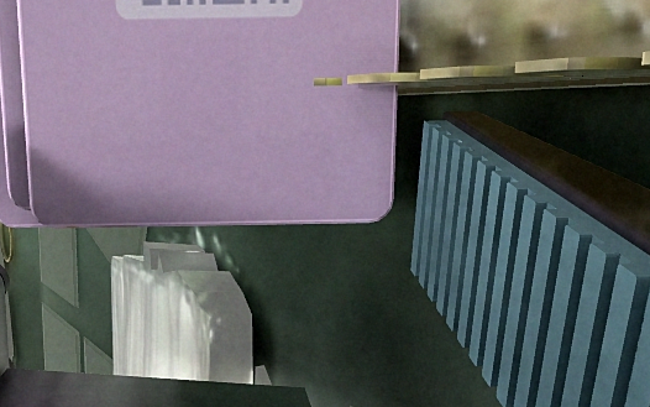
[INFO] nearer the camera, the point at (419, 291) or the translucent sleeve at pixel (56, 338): the point at (419, 291)
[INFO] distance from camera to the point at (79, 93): 4.2 inches
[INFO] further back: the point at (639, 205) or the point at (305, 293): the point at (305, 293)
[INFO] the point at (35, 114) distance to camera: 4.2 inches
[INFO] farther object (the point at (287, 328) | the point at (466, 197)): the point at (287, 328)
